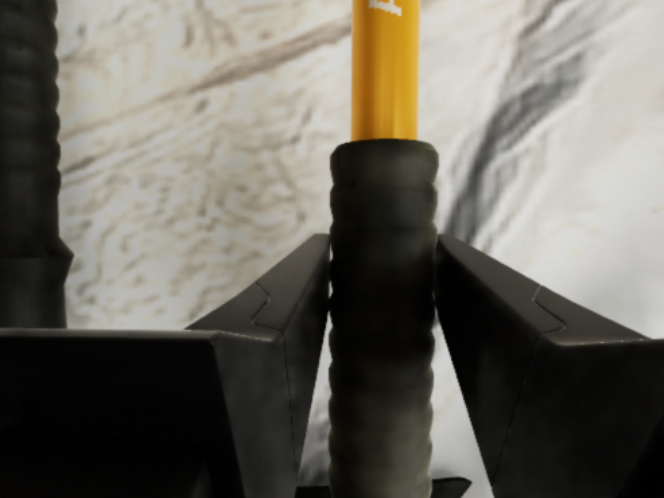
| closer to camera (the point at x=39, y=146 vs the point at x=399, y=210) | point at x=399, y=210 |
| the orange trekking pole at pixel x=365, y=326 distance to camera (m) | 0.09 |
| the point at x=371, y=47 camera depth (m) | 0.10 |
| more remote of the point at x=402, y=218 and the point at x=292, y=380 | point at x=402, y=218 |
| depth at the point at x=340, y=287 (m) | 0.10 |
